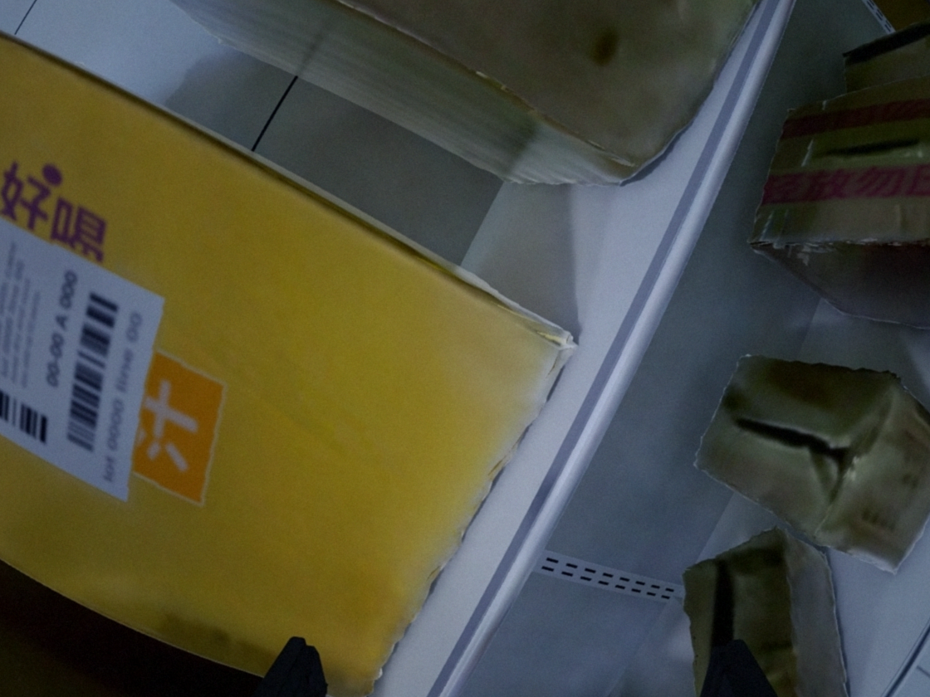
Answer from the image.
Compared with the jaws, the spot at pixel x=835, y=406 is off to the right.
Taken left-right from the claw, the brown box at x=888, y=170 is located 288 millimetres to the right.
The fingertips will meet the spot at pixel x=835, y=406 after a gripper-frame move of 234 millimetres to the right, 18 millimetres down and 256 millimetres forward.
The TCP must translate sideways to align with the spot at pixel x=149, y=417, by 125 millimetres to the left.
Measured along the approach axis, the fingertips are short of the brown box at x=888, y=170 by 276 millimetres.
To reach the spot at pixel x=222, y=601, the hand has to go left.
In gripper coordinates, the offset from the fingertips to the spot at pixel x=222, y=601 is 122 millimetres to the left, 46 millimetres down and 71 millimetres forward.
